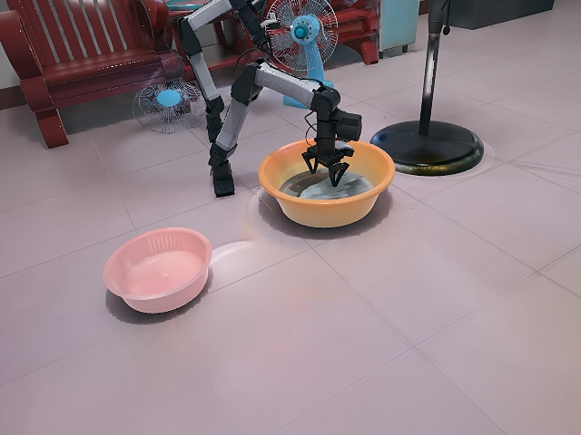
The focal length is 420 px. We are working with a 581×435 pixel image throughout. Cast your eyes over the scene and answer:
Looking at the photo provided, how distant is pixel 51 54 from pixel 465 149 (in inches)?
79.71

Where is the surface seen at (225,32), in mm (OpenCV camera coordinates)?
(-416, -1191, 2704)

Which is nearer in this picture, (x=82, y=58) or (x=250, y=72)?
(x=250, y=72)

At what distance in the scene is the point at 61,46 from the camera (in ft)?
7.05

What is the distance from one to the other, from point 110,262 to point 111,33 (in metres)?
1.67

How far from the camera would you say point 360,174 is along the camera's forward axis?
1428 mm

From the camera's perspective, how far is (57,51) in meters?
2.14

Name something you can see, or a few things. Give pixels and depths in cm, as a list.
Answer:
- wire fan guard (164, 100): 196.3 cm
- small blue electric fan (307, 37): 197.2 cm
- armchair (42, 76): 182.2 cm
- pink plastic basin (164, 261): 118.3 cm

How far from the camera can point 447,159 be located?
144.1cm

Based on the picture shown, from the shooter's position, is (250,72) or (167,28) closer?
(250,72)

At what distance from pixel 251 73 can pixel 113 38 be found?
57.47 inches

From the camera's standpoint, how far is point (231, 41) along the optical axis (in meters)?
2.66

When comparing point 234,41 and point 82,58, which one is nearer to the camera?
point 82,58

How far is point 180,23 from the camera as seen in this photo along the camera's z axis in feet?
5.38

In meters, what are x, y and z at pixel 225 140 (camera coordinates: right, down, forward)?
(-0.211, -0.253, 1.373)

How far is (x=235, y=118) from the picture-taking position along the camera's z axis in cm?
131.3

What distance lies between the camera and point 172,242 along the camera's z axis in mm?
1187

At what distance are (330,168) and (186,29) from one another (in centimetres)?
83.9
